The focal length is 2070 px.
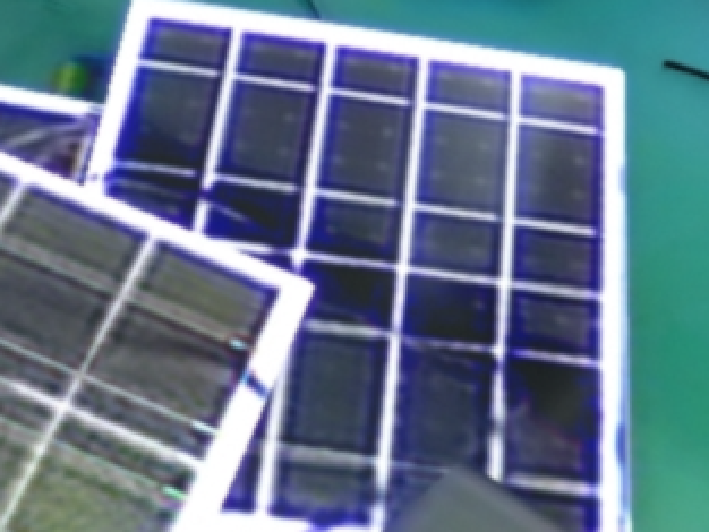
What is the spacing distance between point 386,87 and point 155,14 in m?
0.087

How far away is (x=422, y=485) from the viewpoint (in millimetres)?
596

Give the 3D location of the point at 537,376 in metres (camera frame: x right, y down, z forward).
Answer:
(0.056, 0.034, 0.632)

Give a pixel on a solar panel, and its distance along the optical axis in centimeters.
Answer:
(112,392), 59.0 centimeters

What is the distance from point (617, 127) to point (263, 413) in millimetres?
186

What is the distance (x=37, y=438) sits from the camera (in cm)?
57.2

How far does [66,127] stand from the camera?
2.255ft

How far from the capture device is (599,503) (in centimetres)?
60.0

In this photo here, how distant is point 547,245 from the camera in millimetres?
673

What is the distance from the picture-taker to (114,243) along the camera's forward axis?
62.8cm

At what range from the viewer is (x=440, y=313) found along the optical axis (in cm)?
64.5

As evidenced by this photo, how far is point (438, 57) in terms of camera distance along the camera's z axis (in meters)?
0.733

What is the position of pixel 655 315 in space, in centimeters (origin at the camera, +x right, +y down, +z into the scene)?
(9.8, 1.6, 68.1)
